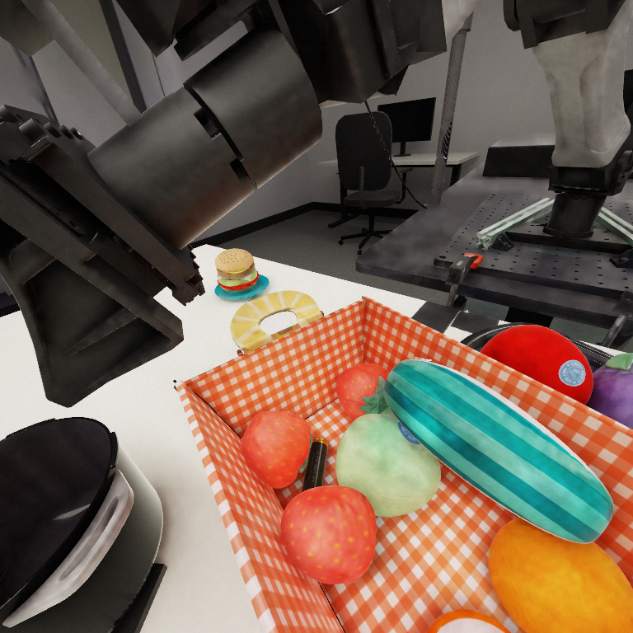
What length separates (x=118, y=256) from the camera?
18.3 centimetres

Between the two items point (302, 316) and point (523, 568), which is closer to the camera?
point (523, 568)

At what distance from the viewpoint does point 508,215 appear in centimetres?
61.4

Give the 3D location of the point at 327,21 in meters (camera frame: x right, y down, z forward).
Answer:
(0.005, -0.133, 0.126)

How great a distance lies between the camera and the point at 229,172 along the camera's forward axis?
13.7 cm

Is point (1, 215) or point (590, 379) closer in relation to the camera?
point (1, 215)

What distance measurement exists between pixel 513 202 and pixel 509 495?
2.495ft

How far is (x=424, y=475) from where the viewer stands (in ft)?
0.543

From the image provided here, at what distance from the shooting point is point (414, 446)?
177 millimetres

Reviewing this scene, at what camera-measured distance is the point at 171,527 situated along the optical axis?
20.6cm

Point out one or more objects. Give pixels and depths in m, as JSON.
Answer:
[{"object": "toy burger", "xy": [239, 269], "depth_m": 0.480}, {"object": "small teal plate", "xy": [260, 286], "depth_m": 0.518}, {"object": "red toy fruit", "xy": [317, 539], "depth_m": 0.144}, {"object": "toy strawberry", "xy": [263, 443], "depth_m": 0.194}]

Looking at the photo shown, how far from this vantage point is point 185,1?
10.4 cm

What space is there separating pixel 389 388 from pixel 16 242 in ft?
0.694

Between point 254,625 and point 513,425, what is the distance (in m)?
0.184

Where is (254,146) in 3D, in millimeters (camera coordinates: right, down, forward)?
(-30, -83, 136)

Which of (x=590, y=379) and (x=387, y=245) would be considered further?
(x=387, y=245)

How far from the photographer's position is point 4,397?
332 mm

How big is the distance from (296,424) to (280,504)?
57 mm
